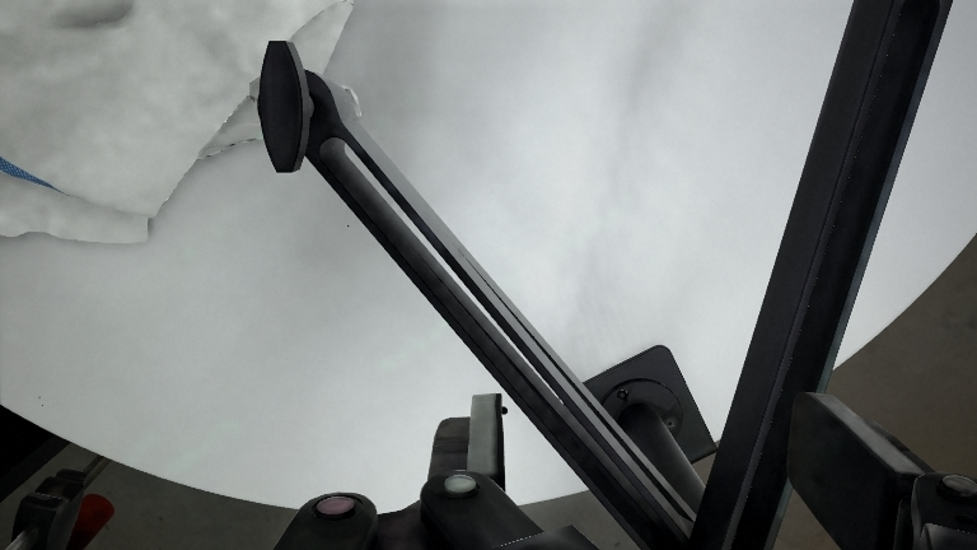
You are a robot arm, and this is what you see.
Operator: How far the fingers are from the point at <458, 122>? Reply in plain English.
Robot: 31.9 centimetres, roughly.
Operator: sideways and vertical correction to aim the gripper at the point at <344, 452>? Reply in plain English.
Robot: Move 12.8 centimetres to the left and 16.1 centimetres down.
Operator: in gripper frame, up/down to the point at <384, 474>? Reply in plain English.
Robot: You need 17.6 centimetres down.
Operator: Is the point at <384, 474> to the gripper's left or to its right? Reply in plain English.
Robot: Left.
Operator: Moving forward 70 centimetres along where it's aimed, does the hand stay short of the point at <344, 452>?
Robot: No.
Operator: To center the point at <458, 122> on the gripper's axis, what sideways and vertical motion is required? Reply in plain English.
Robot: The alignment correction needed for the point at <458, 122> in the gripper frame is 5.1 centimetres to the left and 5.3 centimetres up.
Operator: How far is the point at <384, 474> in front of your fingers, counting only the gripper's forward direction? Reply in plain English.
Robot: That'd be 30.0 centimetres.
